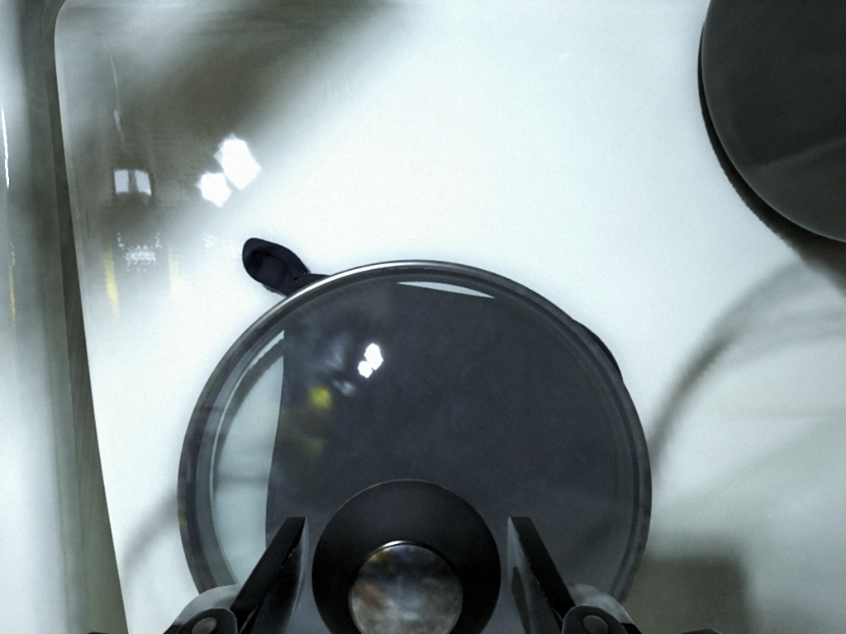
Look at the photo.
Operator: Please state the horizontal and vertical adjustment that aligns the gripper's axis with the black pot holder located at [267, 262]. Use m.
Robot: 0.062 to the left, 0.095 up
Operator: alignment move for the point at [164, 583], in m?
Robot: 0.103 to the left, 0.039 down
Operator: offset fingertips→the point at [623, 51], gripper frame, all three axes
Use m.
Robot: 0.104 to the right, 0.204 up, 0.067 forward
Operator: Is the point at [593, 263] positioned to the left or right of the gripper in this frame?
Robot: right
Operator: The black pot holder located at [267, 262] is how far from the camera, in m?
Robot: 0.156
